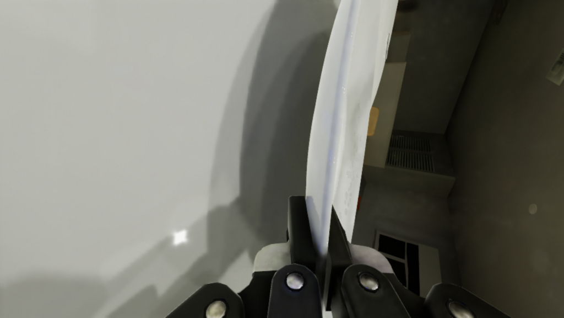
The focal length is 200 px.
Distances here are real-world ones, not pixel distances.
Pixel 221,159 and pixel 243,137: distance?
Answer: ~1.6 cm.
Pixel 315,163 and pixel 262,56: distance?
Answer: ~5.9 cm.
Pixel 226,175 and pixel 358,64: distance?
Answer: ~19.7 cm.
What is the distance between the camera and pixel 315,163?
Answer: ~6.7 cm.
Guess how far pixel 243,137 is from the lens.
Answer: ~9.0 cm.
Estimate the camera's range to pixel 262,56.
Answer: ~9.3 cm.
Give the depth of pixel 221,159 relative to the camera.
Answer: ~8.1 cm.
Tell me how far into the scene pixel 226,175 sits, measured from the camera.
Answer: ~8.5 cm.
